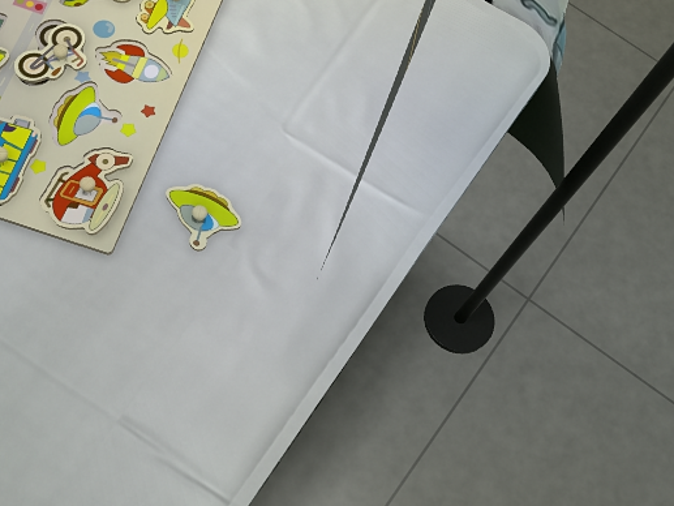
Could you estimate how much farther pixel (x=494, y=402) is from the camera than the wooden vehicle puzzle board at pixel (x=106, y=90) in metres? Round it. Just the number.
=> 0.7
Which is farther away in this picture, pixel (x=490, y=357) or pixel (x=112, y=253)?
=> pixel (x=490, y=357)
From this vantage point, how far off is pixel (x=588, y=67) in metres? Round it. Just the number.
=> 1.8
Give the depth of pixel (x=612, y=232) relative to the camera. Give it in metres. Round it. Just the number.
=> 1.7
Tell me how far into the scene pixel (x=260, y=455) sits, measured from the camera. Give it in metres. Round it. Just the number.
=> 0.7
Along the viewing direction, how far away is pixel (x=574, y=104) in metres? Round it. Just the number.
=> 1.8
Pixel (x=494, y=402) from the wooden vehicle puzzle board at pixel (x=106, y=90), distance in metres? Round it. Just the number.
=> 0.9
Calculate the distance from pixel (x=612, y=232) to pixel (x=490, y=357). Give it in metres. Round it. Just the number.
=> 0.3
